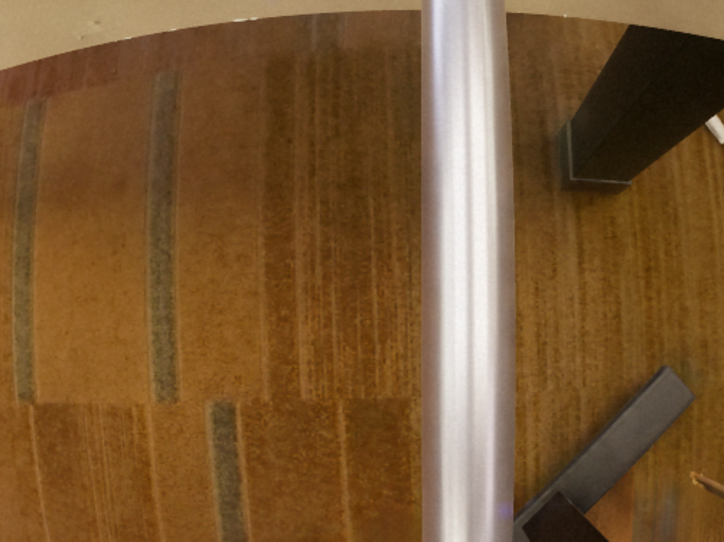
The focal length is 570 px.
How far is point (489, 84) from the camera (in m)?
0.088
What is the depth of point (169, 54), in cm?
89.9
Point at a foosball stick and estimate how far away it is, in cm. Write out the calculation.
Position in the image: (460, 365)
Edge pixels: (421, 235), (514, 235)
Size in the image = 514 - 421 = 93 px
Real size ≈ 1.5 cm
Depth = focal length × real size / size in the image = 570 × 1.5 / 93 = 9.2 cm
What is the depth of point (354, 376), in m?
0.917
